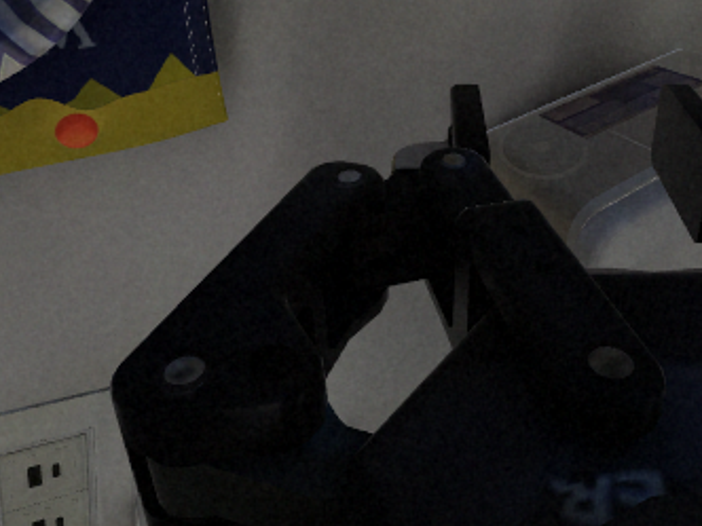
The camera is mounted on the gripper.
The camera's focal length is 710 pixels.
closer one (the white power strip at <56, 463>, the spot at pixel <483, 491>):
The spot at pixel <483, 491>
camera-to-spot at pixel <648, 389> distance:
7 cm
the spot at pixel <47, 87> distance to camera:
25 cm
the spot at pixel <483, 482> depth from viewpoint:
7 cm
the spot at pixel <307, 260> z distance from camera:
10 cm
